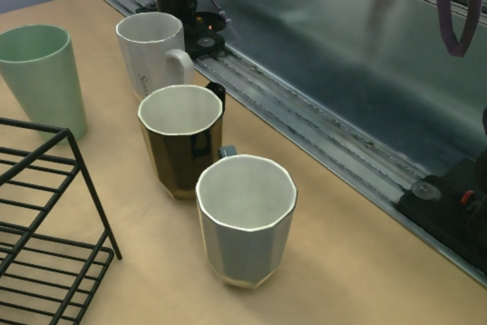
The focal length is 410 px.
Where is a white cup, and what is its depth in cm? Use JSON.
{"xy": [143, 38], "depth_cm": 56.6}
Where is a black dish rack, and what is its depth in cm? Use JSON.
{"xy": [49, 206], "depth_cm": 27.9}
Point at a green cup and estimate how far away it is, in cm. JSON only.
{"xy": [39, 73], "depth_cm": 44.2}
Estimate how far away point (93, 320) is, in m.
0.370
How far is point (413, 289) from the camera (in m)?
0.401
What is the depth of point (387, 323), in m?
0.376
